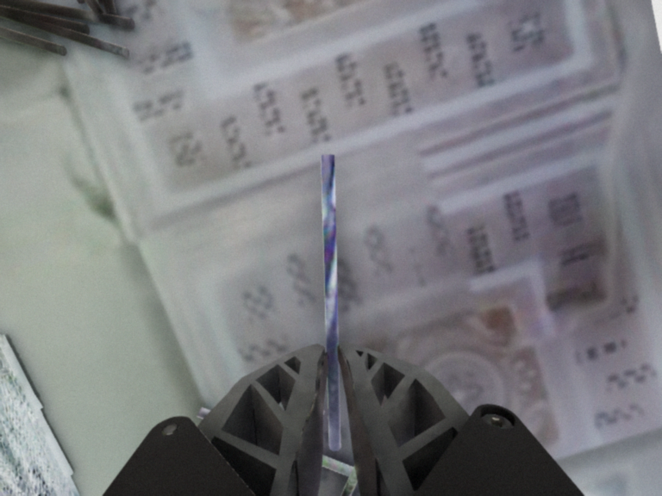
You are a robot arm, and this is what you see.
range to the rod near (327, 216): 109 mm.
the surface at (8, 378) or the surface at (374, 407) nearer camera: The surface at (374, 407).
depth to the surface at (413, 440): 61 mm.
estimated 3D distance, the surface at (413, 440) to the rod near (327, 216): 69 mm.
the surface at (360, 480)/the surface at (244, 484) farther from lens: The surface at (360, 480).
